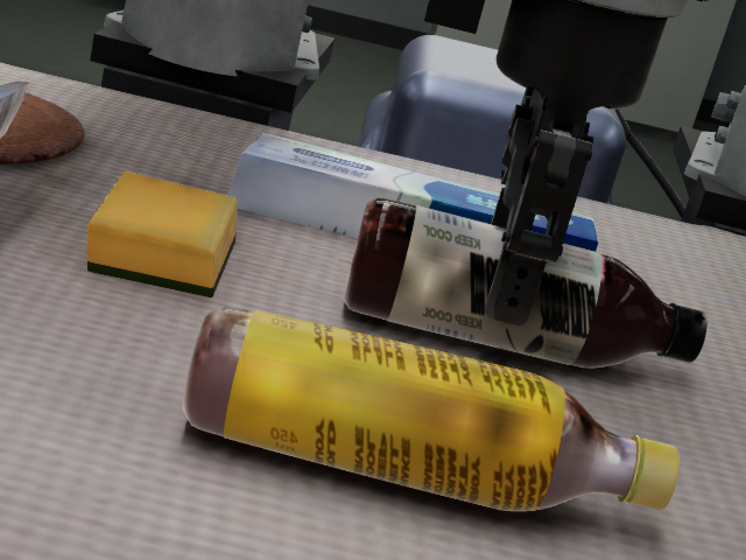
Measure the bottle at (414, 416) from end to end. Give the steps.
True span ~ 18.8 cm
Opposite edges: (191, 360), (634, 471)
Span in pixels = sqrt((634 - 191)**2 + (471 - 360)**2) = 457 px
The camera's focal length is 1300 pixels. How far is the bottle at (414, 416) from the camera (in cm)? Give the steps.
Distance = focal length * true span / span in pixels = 1300 * 18.8 / 457 = 53.5 cm
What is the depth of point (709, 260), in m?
0.922
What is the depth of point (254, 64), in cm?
104.7
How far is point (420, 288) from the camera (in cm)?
67.2
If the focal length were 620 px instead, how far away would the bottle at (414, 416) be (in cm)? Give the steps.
Distance = focal length * true span / span in pixels = 620 * 18.8 / 457 = 25.5 cm
